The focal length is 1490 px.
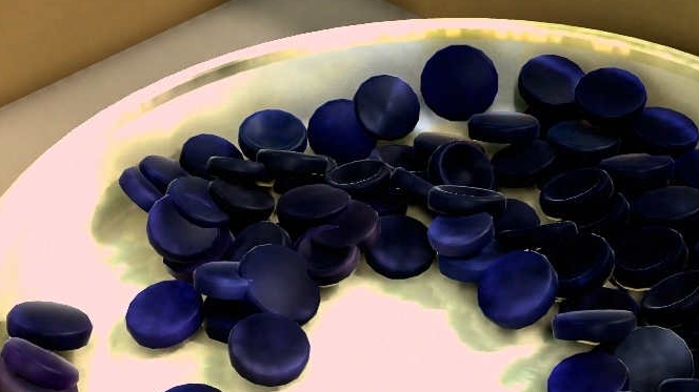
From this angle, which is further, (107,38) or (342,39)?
(107,38)

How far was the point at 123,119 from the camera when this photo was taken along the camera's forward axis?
1.078 feet

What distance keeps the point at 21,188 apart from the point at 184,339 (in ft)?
0.152

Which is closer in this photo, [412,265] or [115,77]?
[412,265]

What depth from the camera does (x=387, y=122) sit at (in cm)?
34.4

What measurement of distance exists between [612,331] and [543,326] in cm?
2.7

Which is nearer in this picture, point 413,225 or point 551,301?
point 551,301

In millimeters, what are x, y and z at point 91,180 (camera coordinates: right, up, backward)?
(-56, 3, -327)

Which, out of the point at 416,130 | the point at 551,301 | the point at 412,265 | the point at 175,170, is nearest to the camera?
the point at 551,301

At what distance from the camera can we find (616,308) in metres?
0.297

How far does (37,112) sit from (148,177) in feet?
0.215

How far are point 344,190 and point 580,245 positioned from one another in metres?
0.054

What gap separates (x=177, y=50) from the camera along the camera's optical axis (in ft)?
1.322

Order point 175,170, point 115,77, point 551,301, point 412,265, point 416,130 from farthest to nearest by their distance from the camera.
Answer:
point 115,77
point 416,130
point 175,170
point 412,265
point 551,301

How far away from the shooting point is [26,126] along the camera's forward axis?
37.7cm

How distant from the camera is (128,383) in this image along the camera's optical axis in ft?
0.963

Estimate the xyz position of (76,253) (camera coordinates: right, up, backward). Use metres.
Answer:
(-0.060, -0.013, -0.327)

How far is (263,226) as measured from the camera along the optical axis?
313 mm

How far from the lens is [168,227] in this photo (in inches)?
12.38

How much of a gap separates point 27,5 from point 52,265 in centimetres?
8.8

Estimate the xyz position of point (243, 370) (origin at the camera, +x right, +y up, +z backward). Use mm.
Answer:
(-20, -33, -287)

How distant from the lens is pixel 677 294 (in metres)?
0.293

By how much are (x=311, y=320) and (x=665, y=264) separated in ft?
0.237
